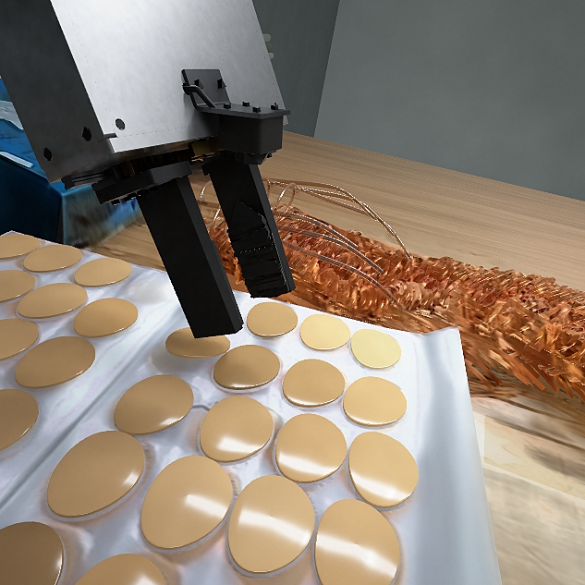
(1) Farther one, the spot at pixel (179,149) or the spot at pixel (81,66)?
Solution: I'd go with the spot at pixel (179,149).
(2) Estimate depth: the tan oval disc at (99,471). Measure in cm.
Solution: 22.3 cm.
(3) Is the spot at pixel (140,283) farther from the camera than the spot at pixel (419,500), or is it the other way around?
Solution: The spot at pixel (140,283) is further.
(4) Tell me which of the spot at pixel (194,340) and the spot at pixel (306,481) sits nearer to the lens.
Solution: the spot at pixel (306,481)
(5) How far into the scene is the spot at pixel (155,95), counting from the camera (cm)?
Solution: The depth is 21.1 cm.
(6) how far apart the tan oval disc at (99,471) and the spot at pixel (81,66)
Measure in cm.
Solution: That's roughly 16.9 cm.
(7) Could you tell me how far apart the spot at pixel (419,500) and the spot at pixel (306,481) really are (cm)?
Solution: roughly 5.7 cm
